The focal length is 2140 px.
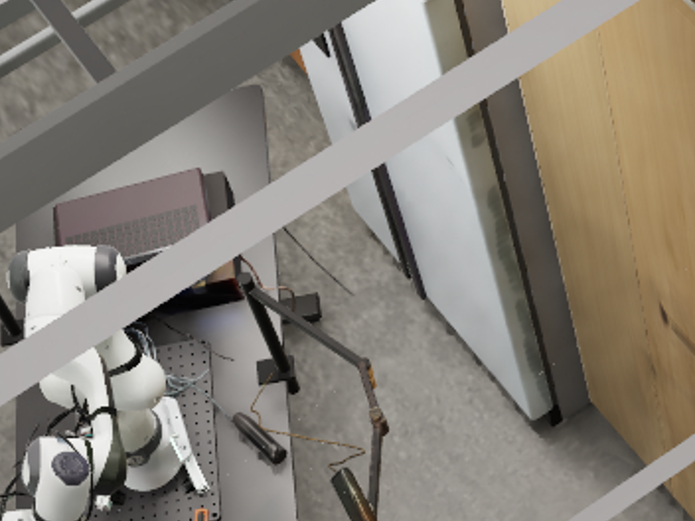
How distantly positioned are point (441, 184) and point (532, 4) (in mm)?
871

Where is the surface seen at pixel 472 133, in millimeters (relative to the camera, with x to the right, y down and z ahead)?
(254, -257, 4335)

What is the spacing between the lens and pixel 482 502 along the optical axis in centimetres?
527.2

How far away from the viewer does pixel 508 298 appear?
482.3cm

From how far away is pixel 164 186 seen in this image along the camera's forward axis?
4.826m

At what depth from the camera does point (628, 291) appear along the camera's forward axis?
4.360m

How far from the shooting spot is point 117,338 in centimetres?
417.7

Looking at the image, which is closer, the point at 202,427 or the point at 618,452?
the point at 202,427

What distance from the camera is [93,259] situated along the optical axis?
3975 millimetres

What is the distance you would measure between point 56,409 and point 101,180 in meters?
0.616

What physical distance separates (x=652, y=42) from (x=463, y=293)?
176.0 centimetres

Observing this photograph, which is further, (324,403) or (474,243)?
(324,403)

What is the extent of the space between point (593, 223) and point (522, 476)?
115.3 centimetres

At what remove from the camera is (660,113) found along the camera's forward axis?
3.584 metres

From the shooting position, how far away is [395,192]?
202.65 inches

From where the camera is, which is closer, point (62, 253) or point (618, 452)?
point (62, 253)

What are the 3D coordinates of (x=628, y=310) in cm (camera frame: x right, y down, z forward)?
(58.6, 10.4, 444.4)
